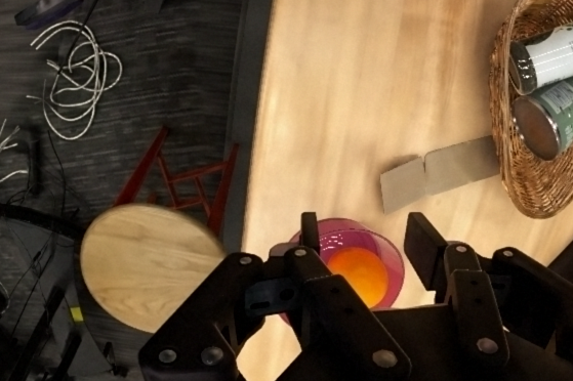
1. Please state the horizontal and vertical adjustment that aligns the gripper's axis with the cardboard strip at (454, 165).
right by 12.3 cm; down by 1.1 cm
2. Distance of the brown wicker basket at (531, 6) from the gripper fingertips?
27.1 cm
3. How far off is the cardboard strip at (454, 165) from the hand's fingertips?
19.9 cm
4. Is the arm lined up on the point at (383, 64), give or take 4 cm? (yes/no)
no
